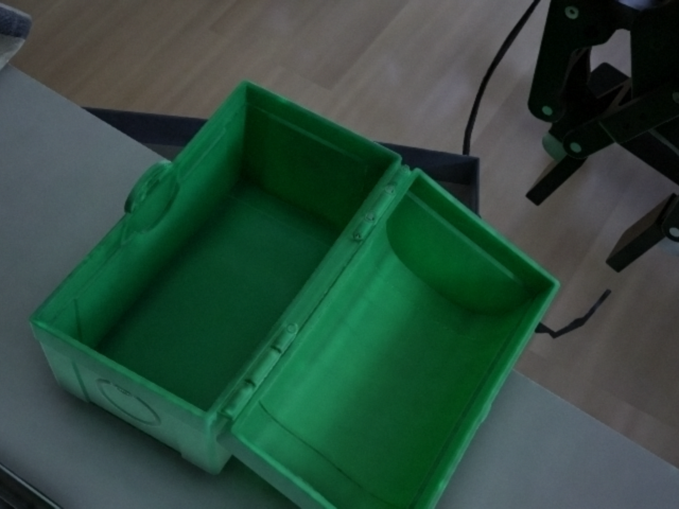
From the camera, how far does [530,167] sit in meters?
1.31

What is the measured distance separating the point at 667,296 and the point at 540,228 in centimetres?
15.6

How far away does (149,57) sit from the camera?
1.38 m

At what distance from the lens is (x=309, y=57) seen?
1.39 m

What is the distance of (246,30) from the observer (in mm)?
1415

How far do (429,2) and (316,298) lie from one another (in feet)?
3.65

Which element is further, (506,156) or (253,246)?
(506,156)

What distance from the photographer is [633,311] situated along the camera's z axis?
120.9cm

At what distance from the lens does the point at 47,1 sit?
4.674ft

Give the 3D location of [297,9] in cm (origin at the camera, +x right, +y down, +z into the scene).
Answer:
(-5.4, -31.4, 144.1)

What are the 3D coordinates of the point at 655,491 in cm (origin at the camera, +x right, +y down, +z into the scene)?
(12.2, 9.2, 43.8)

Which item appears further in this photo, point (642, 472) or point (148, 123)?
point (148, 123)

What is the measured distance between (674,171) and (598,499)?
832 mm

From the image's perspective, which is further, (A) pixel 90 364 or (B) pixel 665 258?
(B) pixel 665 258

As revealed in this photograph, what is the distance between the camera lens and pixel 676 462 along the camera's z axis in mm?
1111

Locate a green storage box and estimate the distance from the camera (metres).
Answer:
(377,332), 0.456 metres

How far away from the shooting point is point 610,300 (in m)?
1.22

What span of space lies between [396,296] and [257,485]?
96 millimetres
